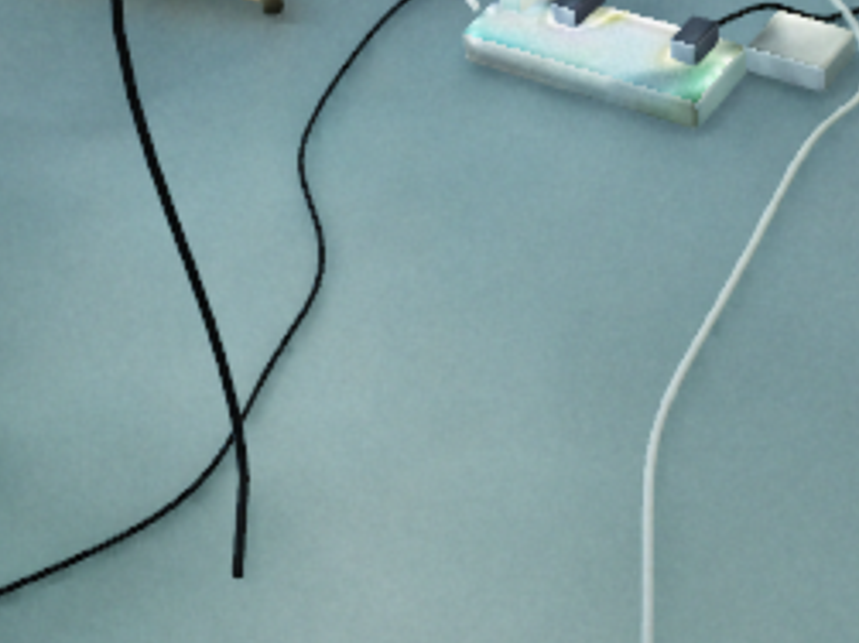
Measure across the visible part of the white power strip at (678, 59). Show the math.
True span ≈ 32.3 cm
Edge pixels: (472, 22), (827, 86)
Span in pixels = sqrt((827 - 472)^2 + (86 - 22)^2) = 361 px
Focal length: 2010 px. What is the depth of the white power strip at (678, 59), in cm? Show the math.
Depth = focal length * true span / span in pixels = 2010 * 32.3 / 361 = 179.8 cm
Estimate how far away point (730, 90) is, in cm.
176.2
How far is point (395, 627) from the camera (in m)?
1.369
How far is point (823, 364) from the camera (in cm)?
150.5
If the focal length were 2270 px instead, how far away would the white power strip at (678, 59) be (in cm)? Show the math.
Depth = focal length * true span / span in pixels = 2270 * 32.3 / 361 = 203.1 cm
